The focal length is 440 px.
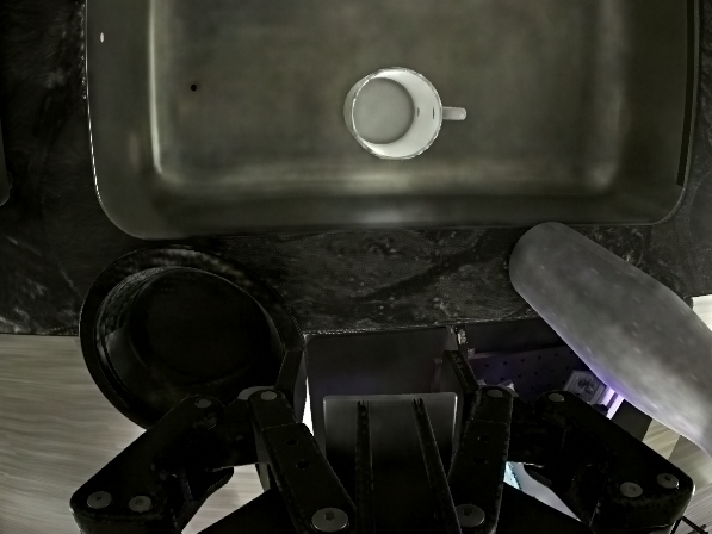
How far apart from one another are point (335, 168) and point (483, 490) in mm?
392

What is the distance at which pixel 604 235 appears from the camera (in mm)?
345

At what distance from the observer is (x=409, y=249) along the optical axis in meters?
0.33

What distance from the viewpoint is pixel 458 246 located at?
333 millimetres

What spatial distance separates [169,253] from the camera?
0.878ft

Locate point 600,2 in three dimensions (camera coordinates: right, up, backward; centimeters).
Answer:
(28.6, 30.6, -38.8)

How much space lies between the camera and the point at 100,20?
259 mm

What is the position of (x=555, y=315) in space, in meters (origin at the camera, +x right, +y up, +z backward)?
(0.132, -0.033, -0.268)

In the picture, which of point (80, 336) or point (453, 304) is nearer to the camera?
point (80, 336)

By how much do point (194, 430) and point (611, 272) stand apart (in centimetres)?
24.0

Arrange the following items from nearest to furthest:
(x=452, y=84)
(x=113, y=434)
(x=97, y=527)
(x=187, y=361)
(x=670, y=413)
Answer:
(x=97, y=527), (x=670, y=413), (x=187, y=361), (x=452, y=84), (x=113, y=434)

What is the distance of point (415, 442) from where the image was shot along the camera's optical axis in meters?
0.10

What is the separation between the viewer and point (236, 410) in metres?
0.12

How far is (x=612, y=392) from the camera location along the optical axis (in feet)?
1.68

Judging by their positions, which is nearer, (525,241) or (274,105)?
(525,241)

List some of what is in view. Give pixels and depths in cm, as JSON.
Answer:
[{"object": "white mug", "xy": [397, 125], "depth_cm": 42.5}]

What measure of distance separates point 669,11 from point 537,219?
0.892 feet

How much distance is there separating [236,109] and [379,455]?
0.39 meters
